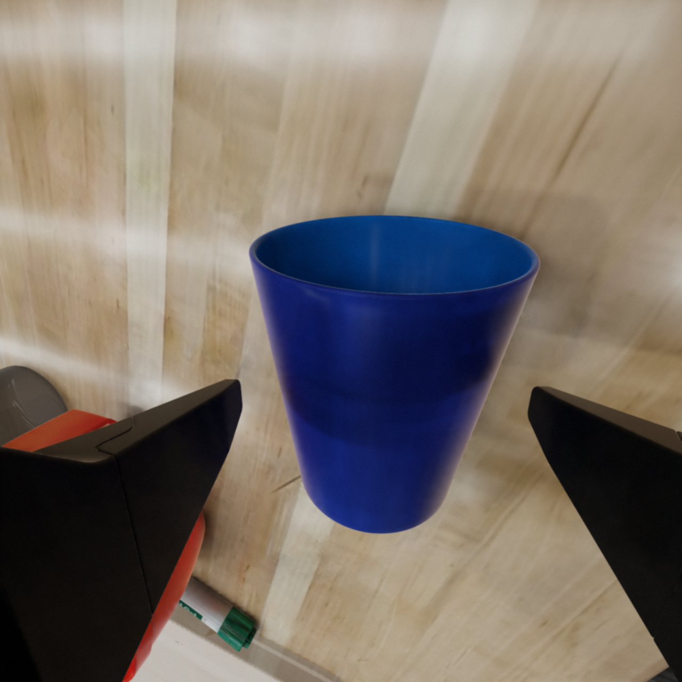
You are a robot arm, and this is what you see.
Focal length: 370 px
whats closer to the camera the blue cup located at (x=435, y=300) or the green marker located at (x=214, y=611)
blue cup
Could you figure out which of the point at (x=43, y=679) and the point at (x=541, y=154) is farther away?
point at (x=541, y=154)
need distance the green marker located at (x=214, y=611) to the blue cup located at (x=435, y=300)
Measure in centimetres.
33.6
